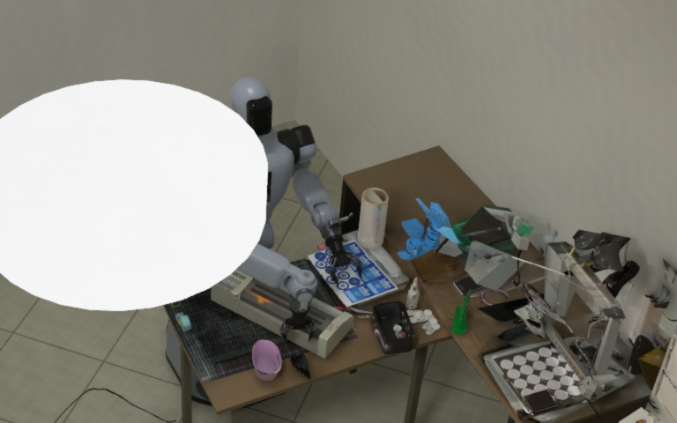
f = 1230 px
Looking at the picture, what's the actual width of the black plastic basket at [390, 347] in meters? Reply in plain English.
Width-wise, the black plastic basket at [390, 347] comes in at 0.13m.
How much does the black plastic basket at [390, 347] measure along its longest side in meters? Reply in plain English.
In real life, the black plastic basket at [390, 347] is about 0.20m long.
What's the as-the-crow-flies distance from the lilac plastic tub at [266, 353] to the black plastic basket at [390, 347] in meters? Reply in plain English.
The lilac plastic tub at [266, 353] and the black plastic basket at [390, 347] are 0.44m apart.
